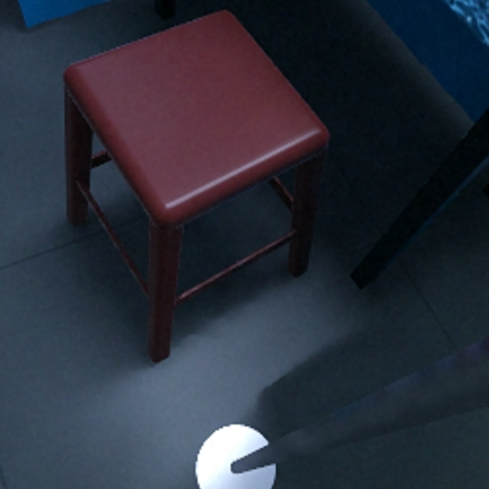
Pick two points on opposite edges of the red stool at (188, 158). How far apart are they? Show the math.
Physical size ≈ 39.0 cm
Edges: (121, 45), (250, 263)
Size in pixels = √((250 − 121)² + (263 − 45)²) = 253 px
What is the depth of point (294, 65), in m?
1.372
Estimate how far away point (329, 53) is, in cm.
141.0
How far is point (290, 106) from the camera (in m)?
0.717
